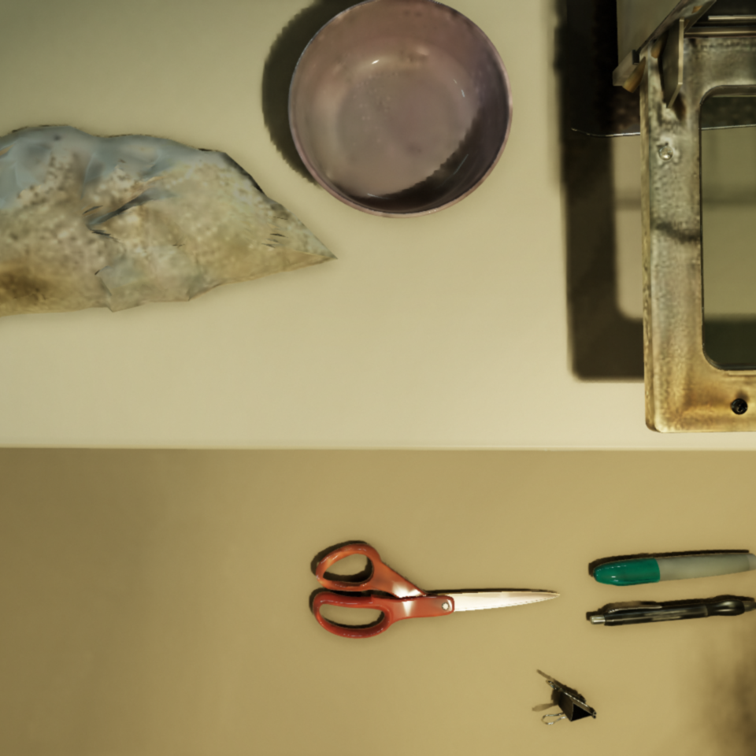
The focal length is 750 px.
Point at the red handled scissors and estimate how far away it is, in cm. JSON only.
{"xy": [402, 587], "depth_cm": 63.7}
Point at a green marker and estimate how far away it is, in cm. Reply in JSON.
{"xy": [672, 567], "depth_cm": 63.1}
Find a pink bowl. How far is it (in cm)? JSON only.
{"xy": [426, 108], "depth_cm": 43.4}
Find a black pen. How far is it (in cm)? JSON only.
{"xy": [707, 609], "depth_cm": 63.2}
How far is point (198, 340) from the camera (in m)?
0.436
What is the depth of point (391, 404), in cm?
43.4
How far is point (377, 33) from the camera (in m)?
0.419
